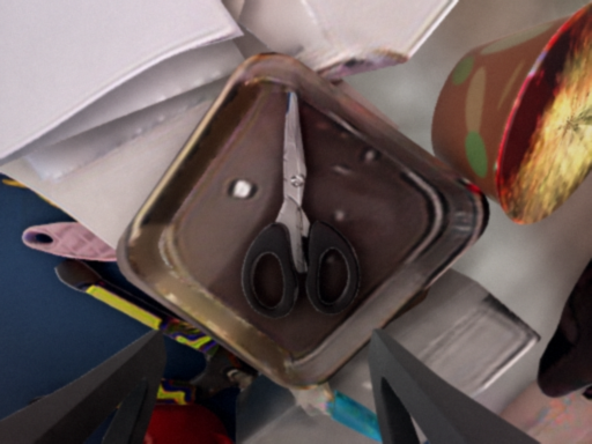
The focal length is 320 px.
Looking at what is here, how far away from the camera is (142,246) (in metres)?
0.176

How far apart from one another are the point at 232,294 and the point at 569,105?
0.625ft

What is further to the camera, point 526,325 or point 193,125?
point 526,325

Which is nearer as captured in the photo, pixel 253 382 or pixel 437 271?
pixel 437 271

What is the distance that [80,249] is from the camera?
0.220 meters

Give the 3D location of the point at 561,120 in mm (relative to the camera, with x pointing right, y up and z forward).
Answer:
(121, 46, 148)

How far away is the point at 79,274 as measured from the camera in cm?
21.8

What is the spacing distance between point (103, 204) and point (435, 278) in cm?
19.5

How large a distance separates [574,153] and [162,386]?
30.4 centimetres

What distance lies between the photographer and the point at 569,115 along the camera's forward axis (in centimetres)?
14.9

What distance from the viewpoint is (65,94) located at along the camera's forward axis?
0.478ft

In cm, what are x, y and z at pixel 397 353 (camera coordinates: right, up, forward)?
(2.8, -3.6, 8.9)

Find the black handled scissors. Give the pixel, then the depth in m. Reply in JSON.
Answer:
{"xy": [271, 235], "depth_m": 0.173}

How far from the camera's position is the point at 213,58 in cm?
16.0

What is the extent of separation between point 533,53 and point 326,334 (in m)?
0.171

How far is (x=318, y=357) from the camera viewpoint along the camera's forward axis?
0.191 metres

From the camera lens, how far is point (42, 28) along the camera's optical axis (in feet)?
0.457

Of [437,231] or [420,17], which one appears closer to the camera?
[420,17]
